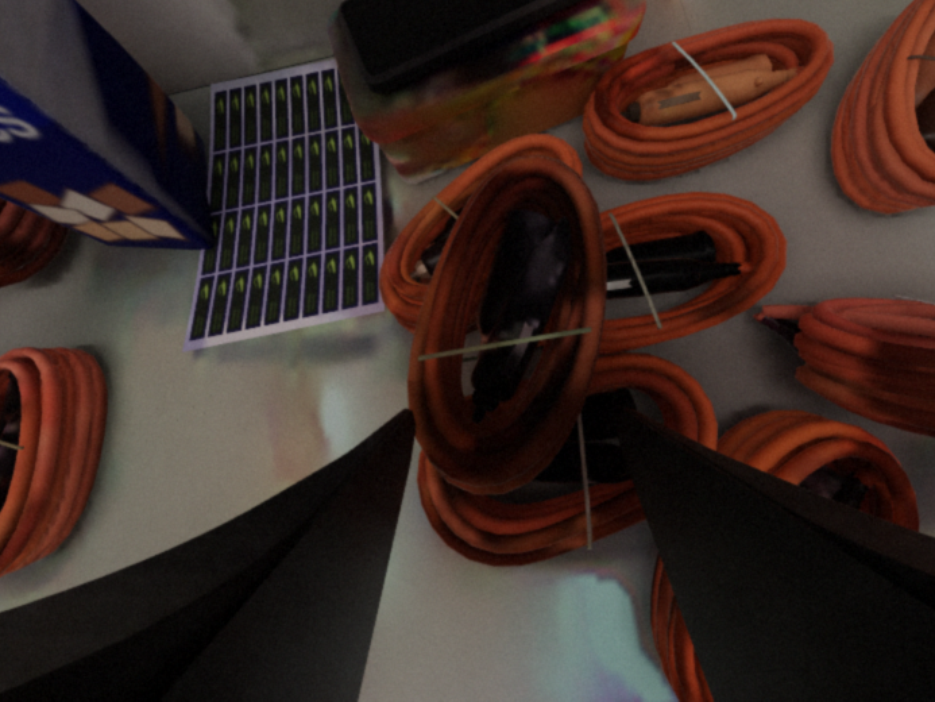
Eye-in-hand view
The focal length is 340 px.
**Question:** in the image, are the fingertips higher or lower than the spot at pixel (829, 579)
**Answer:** Higher.

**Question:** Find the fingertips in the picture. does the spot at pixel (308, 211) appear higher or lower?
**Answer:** Higher.

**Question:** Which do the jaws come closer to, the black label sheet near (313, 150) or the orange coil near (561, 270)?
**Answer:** The orange coil.

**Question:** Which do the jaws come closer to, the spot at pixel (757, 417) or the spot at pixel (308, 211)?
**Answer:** The spot at pixel (757, 417).

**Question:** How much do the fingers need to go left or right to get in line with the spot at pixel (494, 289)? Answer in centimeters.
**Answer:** Left 0.7 centimeters.

